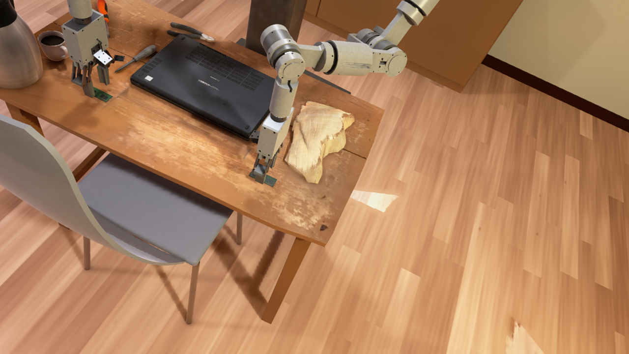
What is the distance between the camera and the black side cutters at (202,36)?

141 cm

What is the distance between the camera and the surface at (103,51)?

110 cm

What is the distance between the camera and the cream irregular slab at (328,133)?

124 cm

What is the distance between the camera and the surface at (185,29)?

141 cm

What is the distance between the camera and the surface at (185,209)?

138 cm

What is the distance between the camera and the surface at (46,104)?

113 cm

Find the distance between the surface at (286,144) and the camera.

124 cm

